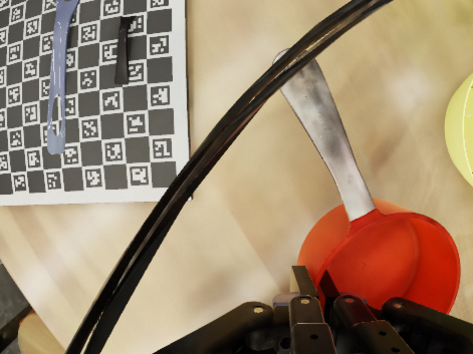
whats the distance gripper tips -> the blue fork at column 62, row 10
[A] 27.8 cm [B] 13.7 cm
A
Quick one: gripper-relative move to the black fork at column 123, row 63, all three components?
[A] 12.6 cm left, 13.4 cm up and 8.0 cm forward [B] 12.6 cm right, 13.4 cm up and 8.0 cm forward [C] 12.6 cm left, 13.4 cm down and 8.0 cm forward [D] 12.6 cm right, 13.4 cm down and 8.0 cm forward
A
